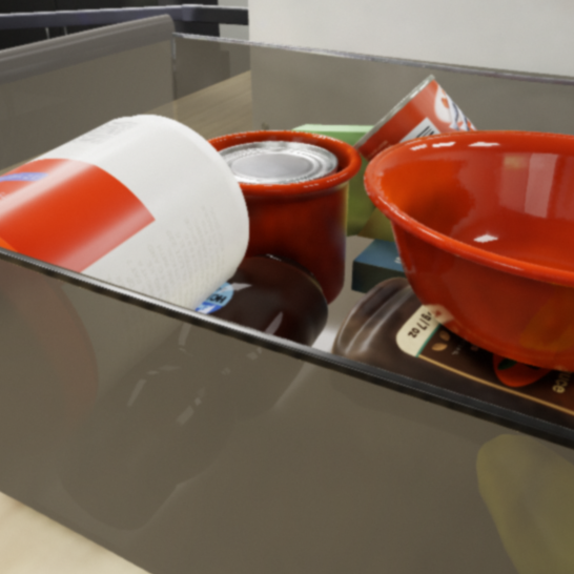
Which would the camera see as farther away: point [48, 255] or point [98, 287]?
point [48, 255]

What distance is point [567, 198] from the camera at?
approximately 0.318 m

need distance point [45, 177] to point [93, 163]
approximately 0.018 m

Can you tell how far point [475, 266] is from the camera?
approximately 0.214 m

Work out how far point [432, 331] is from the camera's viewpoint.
approximately 0.268 m

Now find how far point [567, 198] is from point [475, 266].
approximately 0.133 m

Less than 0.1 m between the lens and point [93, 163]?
nope

